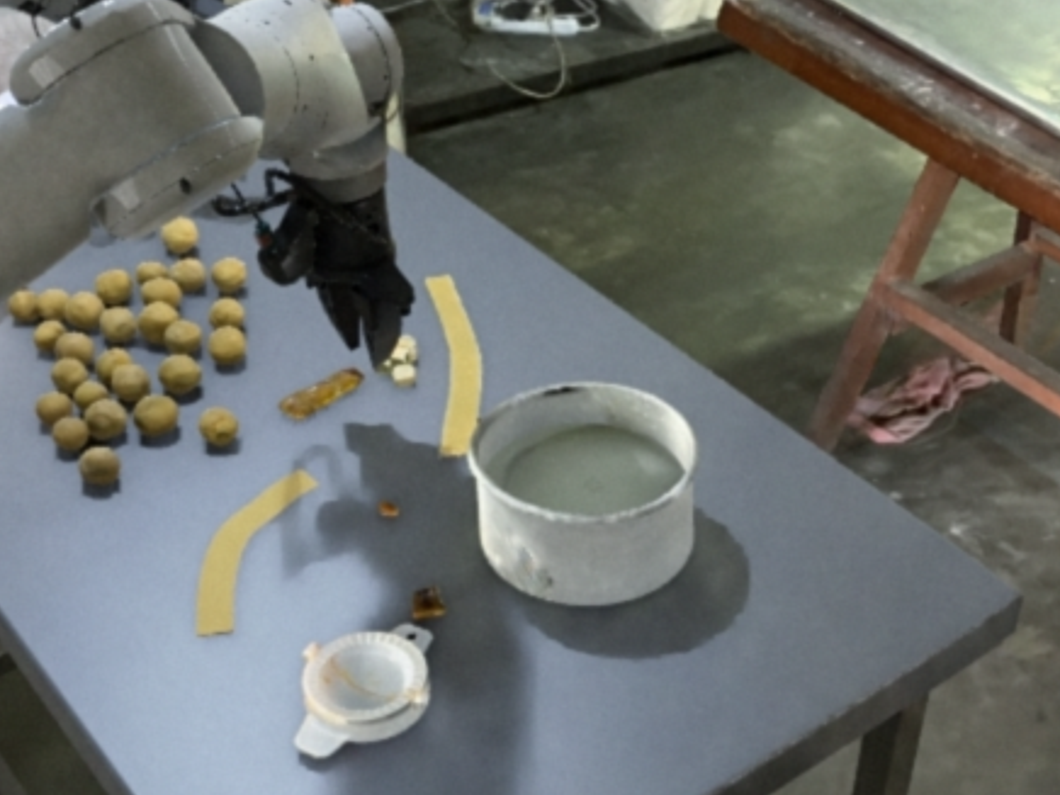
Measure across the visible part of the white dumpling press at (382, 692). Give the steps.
Actual span: about 9.0 cm
Edge pixels: (304, 689), (429, 694)
Span in pixels = sqrt((429 - 304)^2 + (694 - 689)^2) = 125 px
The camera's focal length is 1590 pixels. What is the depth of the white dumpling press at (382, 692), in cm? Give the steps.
Distance from the camera = focal length * actual span / span in pixels = 1590 * 9.0 / 125 = 114.5 cm
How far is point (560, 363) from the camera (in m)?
1.48
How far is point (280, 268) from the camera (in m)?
1.23
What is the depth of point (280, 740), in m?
1.12
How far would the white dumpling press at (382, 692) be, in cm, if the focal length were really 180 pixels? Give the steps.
Distance from the camera = focal length * actual span / span in pixels = 180 * 9.0 / 125 = 13.0 cm
